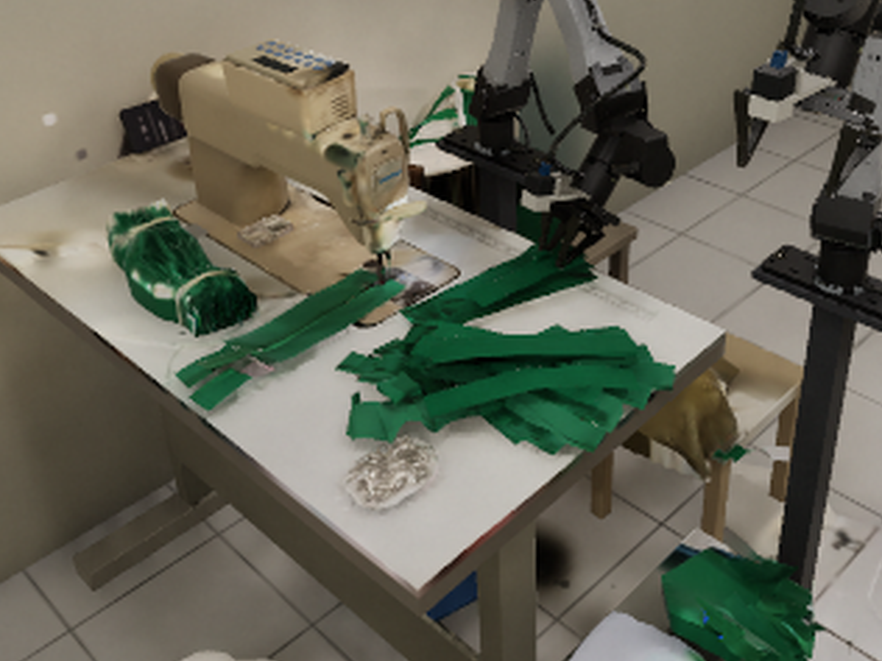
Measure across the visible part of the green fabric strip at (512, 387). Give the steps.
Physical span ≈ 25.0 cm
Edges: (424, 399), (633, 371)
Apparent span = √((633 − 424)² + (399 − 371)²) = 211 px
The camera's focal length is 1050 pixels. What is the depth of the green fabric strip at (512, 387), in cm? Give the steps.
Distance from the camera = focal length × physical span ÷ apparent span = 1050 × 25.0 ÷ 211 = 124.4 cm
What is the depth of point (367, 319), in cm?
137.8
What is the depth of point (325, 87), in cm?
135.9
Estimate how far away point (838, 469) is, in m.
2.136
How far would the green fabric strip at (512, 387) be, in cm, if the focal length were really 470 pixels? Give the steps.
Distance from the camera = focal length × physical span ÷ apparent span = 470 × 25.0 ÷ 211 = 55.7 cm
